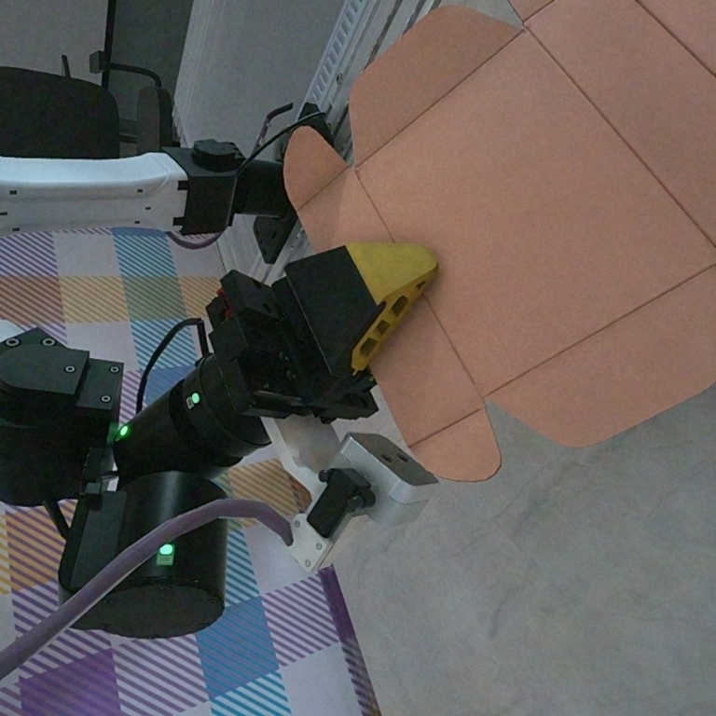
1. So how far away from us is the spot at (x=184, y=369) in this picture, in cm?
approximately 79.3 cm
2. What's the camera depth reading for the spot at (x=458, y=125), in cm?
approximately 24.7 cm
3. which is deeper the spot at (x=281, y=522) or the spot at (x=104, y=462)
the spot at (x=104, y=462)
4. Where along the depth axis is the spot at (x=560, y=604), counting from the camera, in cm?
approximately 37.3 cm
